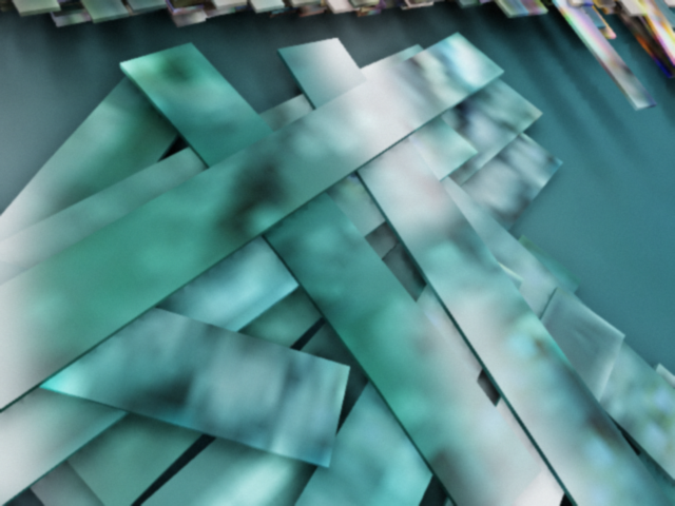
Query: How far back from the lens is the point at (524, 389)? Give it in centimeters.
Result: It's 12.4 centimeters away.
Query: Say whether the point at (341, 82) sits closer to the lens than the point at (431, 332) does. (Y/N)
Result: N
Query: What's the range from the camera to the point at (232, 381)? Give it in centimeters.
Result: 10.8 centimeters, roughly.
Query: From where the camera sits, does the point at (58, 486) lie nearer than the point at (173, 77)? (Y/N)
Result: Y
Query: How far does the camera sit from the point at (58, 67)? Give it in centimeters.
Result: The depth is 14.9 centimeters.
